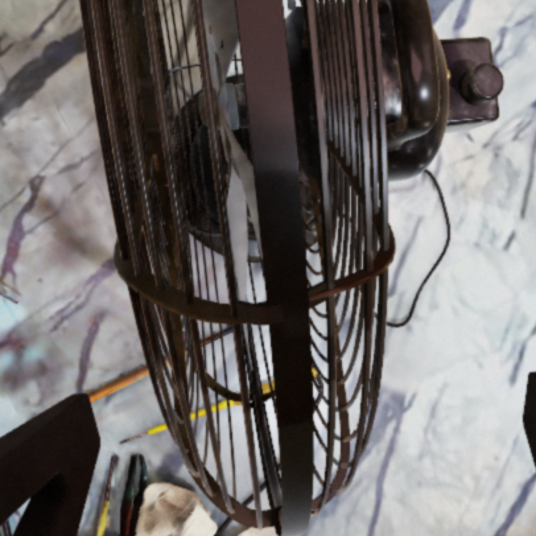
- Left of the end effector or right of it, where's the black wire fan cage @ (137, 161)?
a) left
b) right
- a
- Which would be closer to the fingertips, point (223, 485) or the black table fan @ (302, 93)?
a) point (223, 485)
b) the black table fan @ (302, 93)
- a
- How far must you still advance to be level with point (361, 4)?
a) 7 inches
b) 3 inches
- b
- Compute the distance between the fingertips and point (354, 462).
a) 2 inches
b) 4 inches
- b
- Teleop check: in the wrist view, should I jog up or down to line up with point (361, 4), and how far?
a) up: 3 inches
b) down: 3 inches
- a
- Which way is point (361, 4) from the gripper, left or right?
a) right
b) left
- a
